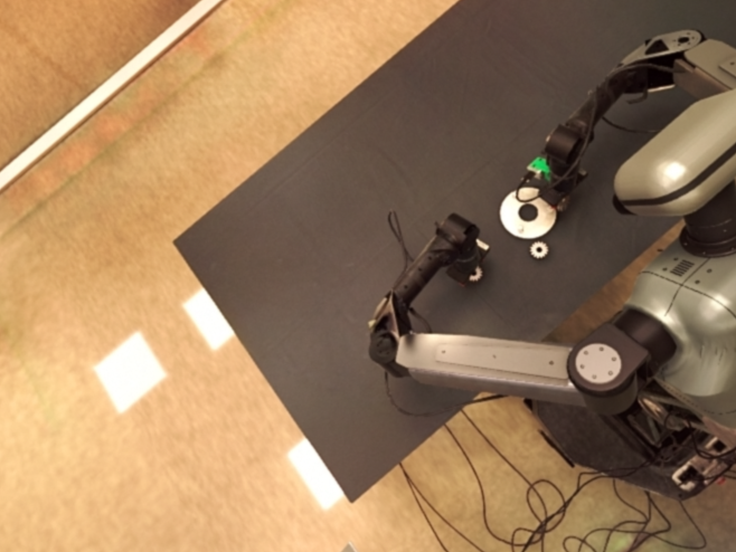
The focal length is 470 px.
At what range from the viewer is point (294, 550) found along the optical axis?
1.978m

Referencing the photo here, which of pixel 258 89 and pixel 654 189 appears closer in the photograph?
pixel 654 189

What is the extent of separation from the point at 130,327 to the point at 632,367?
2359 millimetres

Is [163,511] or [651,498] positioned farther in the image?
[163,511]

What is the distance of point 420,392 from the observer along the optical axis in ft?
3.778

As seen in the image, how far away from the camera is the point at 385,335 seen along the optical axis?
849mm

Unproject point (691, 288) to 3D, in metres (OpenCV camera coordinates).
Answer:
(0.429, 0.017, 0.606)

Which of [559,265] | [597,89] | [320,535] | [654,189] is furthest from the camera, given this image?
[320,535]

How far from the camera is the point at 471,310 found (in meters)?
1.173

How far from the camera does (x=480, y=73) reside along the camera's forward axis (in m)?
1.327

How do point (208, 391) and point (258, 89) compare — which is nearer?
point (208, 391)

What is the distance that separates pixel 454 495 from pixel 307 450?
652 millimetres

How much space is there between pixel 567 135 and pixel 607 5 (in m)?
0.696

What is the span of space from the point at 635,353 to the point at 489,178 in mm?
723

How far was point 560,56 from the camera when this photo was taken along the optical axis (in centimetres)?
128.7

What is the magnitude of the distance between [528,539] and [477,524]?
19.9 centimetres

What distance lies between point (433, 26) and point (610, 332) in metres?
1.120

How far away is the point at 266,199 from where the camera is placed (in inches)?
54.16

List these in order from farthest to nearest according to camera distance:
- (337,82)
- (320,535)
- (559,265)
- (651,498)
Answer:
(337,82) → (320,535) → (651,498) → (559,265)

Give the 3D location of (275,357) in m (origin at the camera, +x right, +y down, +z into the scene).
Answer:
(-0.242, 0.214, 1.254)

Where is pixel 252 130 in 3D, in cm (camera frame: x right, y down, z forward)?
(-61.2, -77.6, 253.6)

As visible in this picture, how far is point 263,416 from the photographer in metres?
2.146

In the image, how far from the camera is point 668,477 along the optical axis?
1471 mm
